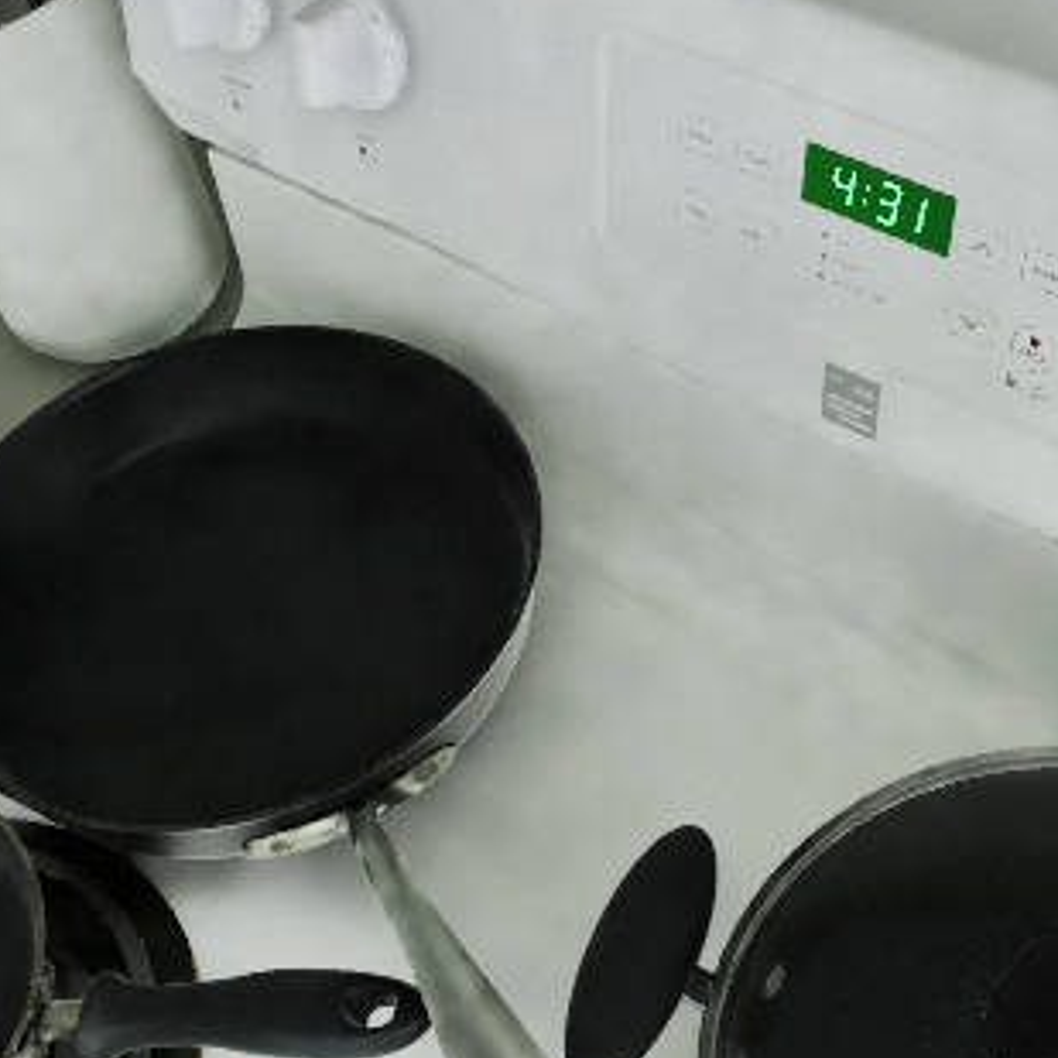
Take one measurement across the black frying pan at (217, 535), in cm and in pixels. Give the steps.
True size ≈ 21.1 cm
Edges: (233, 855), (530, 456)
Apparent size = √((530 - 233)² + (855 - 456)²) = 497 px
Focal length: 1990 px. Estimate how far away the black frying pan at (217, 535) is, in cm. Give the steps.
Depth = focal length × true size / apparent size = 1990 × 21.1 / 497 = 84.5 cm
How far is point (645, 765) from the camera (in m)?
0.837
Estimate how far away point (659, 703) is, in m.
0.853
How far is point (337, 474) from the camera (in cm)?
91.9
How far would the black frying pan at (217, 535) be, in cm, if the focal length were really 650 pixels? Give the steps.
Depth = focal length × true size / apparent size = 650 × 21.1 / 497 = 27.6 cm
